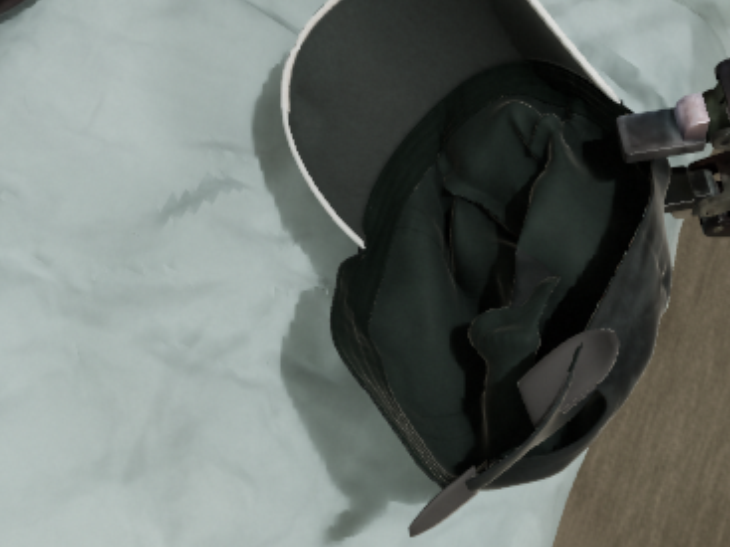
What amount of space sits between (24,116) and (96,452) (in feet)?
0.567

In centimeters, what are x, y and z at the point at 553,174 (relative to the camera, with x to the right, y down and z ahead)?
(8.8, -4.6, 58.2)

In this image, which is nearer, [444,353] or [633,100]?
[444,353]

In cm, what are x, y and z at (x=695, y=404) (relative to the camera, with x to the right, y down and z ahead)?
(48.4, 19.2, 179.5)

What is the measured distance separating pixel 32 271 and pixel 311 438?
0.552 feet

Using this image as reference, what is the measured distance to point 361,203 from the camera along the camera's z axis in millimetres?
635

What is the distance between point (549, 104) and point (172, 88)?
210 millimetres

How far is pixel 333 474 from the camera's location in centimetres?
68.0

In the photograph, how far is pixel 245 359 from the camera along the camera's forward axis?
0.690 metres

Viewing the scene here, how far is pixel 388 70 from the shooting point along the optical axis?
65.2cm

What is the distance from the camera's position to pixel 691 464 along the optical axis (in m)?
1.765

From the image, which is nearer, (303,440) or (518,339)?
(518,339)

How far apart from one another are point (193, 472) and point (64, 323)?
0.105 metres

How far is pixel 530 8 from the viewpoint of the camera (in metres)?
0.584

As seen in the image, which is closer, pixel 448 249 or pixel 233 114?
pixel 448 249

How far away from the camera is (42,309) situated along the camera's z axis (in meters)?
0.665

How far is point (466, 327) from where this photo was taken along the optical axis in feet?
2.036
